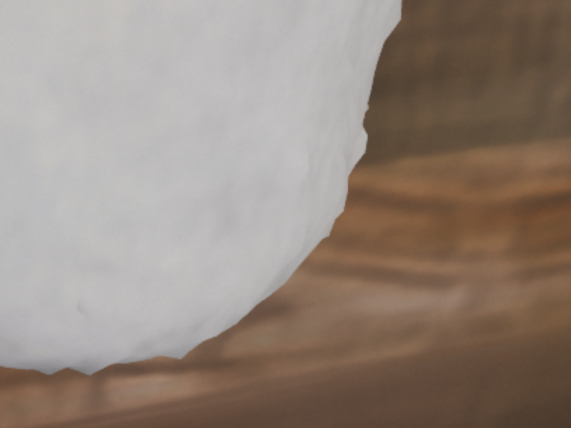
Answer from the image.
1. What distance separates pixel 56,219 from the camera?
6.5 inches.
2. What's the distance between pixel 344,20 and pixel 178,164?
1.1 inches.
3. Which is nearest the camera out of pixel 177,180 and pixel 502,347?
Pixel 177,180.
